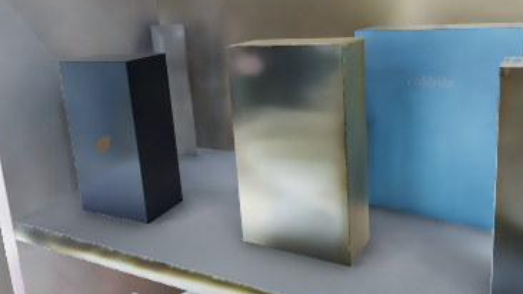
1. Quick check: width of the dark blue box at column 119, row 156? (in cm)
about 8.4 cm
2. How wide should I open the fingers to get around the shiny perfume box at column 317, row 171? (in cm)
about 8.4 cm
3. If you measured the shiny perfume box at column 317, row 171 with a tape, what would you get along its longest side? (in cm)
about 13.8 cm
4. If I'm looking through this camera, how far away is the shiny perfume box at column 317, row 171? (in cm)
about 27.3 cm
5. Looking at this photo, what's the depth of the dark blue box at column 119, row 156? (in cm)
about 34.8 cm
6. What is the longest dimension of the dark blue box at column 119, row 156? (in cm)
about 13.0 cm
